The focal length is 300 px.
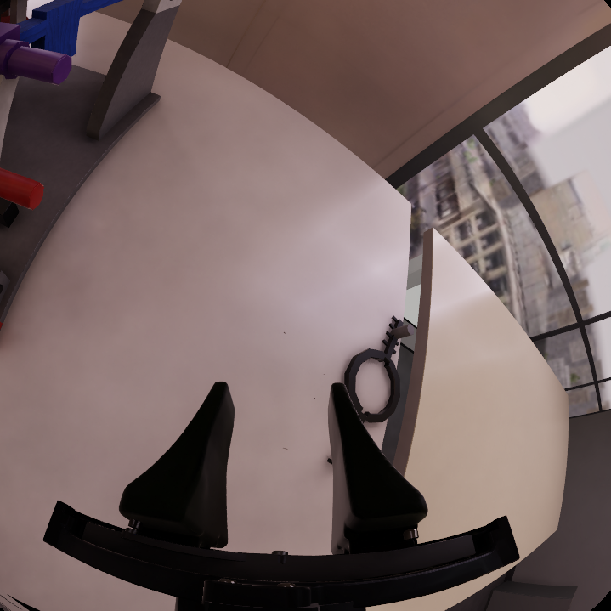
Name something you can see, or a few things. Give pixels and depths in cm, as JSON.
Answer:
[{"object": "red cylinder", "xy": [12, 188], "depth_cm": 9.6}, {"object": "purple rod", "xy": [54, 71], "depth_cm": 6.9}]

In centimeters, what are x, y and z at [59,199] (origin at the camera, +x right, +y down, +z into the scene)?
(-22.1, -9.4, 18.7)

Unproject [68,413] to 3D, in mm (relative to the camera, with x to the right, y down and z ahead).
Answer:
(-178, 83, 162)

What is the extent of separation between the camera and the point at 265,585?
0.142ft

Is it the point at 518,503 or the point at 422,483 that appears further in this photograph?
the point at 518,503

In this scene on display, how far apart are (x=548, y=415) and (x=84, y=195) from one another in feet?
4.44

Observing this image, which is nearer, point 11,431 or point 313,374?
point 11,431

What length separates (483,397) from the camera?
1.601 ft

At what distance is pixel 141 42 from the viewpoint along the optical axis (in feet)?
0.55

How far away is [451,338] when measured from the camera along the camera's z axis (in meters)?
0.47

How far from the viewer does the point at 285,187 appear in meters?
0.35

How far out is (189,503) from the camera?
6.5 centimetres

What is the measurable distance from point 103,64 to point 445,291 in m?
0.67

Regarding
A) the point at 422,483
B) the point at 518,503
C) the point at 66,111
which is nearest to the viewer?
the point at 66,111

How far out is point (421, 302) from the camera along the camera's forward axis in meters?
0.47

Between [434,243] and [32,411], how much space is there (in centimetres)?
63.1

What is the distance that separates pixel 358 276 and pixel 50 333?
1.120 ft

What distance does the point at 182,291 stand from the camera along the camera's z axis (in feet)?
0.80
